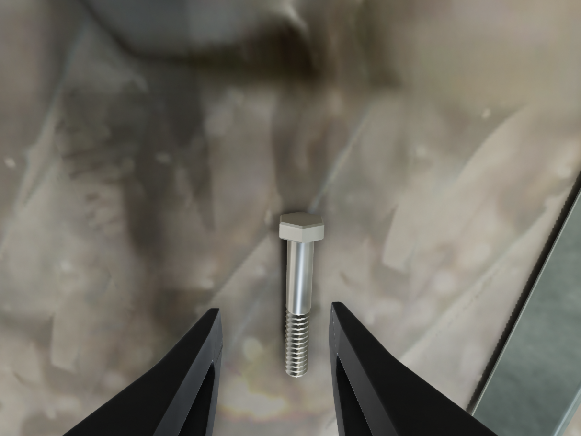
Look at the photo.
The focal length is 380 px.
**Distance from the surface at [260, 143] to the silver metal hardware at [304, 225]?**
0.029 m

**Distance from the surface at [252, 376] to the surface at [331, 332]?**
0.042 m

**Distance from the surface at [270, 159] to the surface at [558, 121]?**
0.088 m

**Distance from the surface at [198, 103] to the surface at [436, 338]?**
0.110 m

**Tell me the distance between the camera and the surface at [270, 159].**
0.117 m

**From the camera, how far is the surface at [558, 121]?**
0.117 m

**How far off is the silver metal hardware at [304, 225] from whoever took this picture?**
0.107 m

